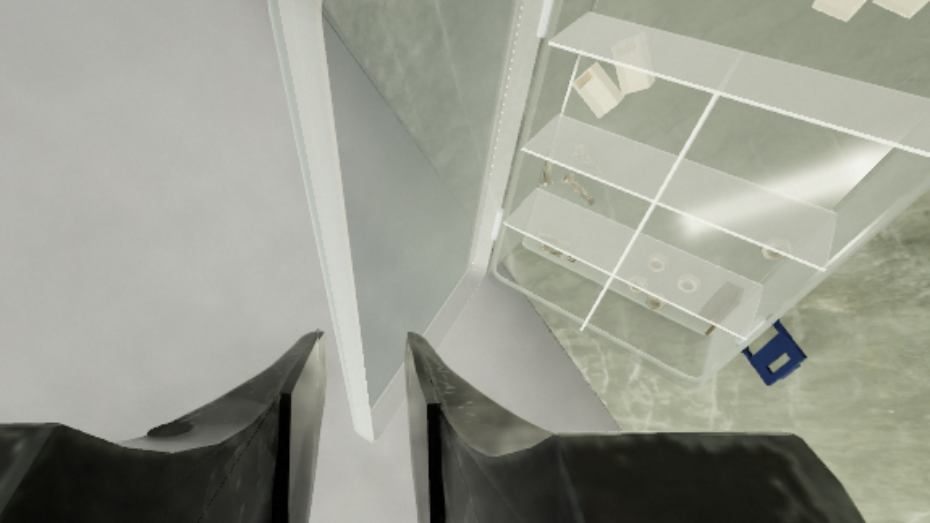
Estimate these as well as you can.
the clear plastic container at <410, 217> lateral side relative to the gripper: right
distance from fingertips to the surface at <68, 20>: 254 mm
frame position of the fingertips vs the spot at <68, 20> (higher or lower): lower
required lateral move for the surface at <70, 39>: left
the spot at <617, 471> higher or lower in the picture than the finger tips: lower
